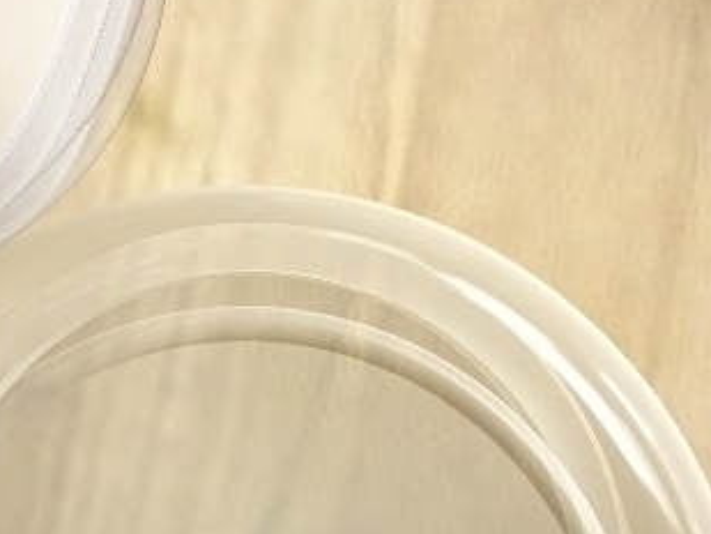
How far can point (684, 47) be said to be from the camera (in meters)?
0.185

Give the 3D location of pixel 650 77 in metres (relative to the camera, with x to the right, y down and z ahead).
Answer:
(0.037, -0.024, 0.185)

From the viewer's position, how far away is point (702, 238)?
0.183m

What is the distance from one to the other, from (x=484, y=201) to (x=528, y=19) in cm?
2.4

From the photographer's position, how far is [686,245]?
183mm

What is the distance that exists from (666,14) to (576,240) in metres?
0.031

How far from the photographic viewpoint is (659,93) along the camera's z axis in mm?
185

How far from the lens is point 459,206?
18.2cm

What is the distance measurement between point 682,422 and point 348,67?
60 mm

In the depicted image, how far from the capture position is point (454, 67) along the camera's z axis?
0.183m

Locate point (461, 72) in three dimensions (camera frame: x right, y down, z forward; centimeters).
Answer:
(1.3, -2.4, 18.3)

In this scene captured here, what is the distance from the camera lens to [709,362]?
0.182 m

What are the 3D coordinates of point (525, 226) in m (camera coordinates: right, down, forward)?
(0.021, -0.005, 0.182)

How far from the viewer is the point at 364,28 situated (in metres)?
0.183

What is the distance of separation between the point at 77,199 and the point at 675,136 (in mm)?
75

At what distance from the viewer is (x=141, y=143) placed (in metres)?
0.180
